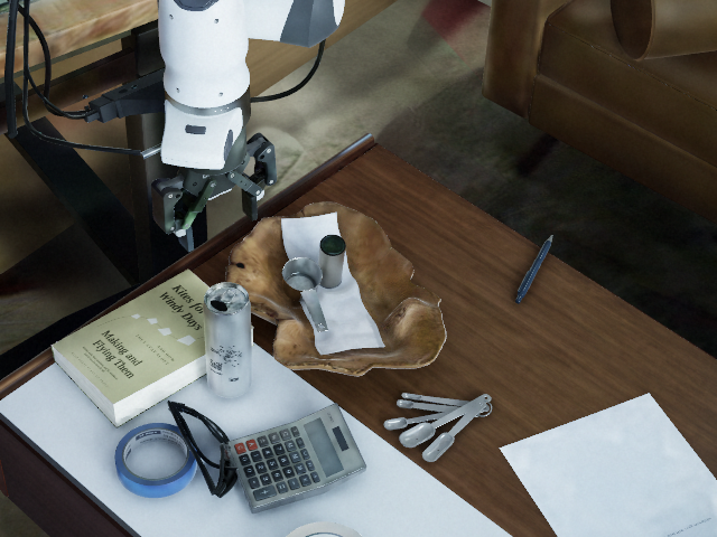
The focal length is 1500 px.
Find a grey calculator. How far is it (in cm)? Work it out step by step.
Position in the image: (304, 470)
Opposite edges: (238, 481), (353, 439)
Span in pixels = √((353 - 238)² + (481 - 439)²) = 122 px
Physical span ≈ 14.4 cm
Distance from the camera = focal length · physical span / span in pixels = 1500 · 14.4 / 122 = 177.0 cm
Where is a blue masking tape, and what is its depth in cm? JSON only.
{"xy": [138, 483], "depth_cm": 172.3}
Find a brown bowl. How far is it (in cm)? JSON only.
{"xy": [294, 344], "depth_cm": 185.8}
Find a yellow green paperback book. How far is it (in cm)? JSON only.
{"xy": [146, 369], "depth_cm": 182.2}
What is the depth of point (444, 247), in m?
2.04
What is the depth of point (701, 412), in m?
1.86
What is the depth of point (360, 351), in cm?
186.9
